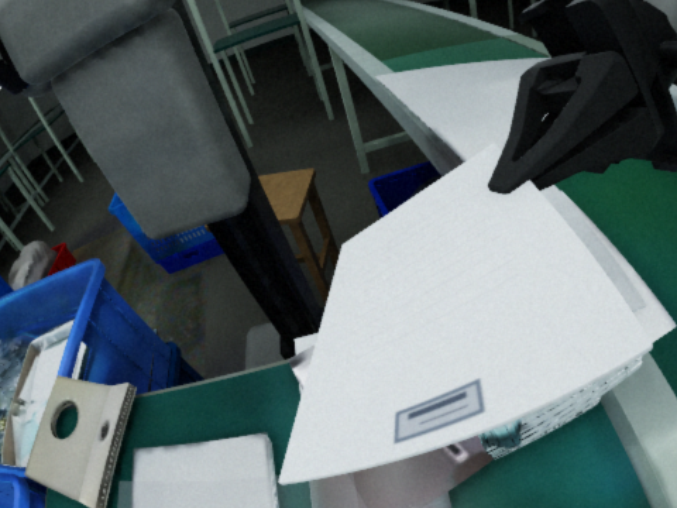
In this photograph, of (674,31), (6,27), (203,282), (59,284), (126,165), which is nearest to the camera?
(674,31)

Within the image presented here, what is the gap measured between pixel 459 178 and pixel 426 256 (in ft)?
0.191

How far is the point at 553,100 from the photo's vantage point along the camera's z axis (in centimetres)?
14.5

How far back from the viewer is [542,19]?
14.5cm

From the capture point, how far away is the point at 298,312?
823 mm

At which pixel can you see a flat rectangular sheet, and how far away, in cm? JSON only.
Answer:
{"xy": [168, 460], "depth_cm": 30.6}

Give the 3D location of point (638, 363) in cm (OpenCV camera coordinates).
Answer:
(21.1, 7.8, 19.0)

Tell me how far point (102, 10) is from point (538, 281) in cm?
39.7

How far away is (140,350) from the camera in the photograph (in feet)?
2.219

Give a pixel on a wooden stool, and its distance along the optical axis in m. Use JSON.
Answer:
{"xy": [288, 209], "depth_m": 1.053}

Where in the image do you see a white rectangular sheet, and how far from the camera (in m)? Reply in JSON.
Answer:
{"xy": [449, 284], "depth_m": 0.122}

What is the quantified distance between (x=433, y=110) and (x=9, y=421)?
1042 mm

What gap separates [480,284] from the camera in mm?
110

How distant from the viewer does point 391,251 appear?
17.3 cm

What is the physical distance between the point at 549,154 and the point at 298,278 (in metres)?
0.725

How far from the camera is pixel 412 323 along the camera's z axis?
12.0 centimetres

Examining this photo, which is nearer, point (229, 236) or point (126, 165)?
point (126, 165)

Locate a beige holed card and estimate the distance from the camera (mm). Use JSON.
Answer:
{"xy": [79, 470], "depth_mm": 309}

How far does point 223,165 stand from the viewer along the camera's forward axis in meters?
0.428

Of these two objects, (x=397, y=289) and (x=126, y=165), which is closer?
(x=397, y=289)

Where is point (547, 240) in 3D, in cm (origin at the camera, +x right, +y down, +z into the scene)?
(6.4, -0.4, 10.0)
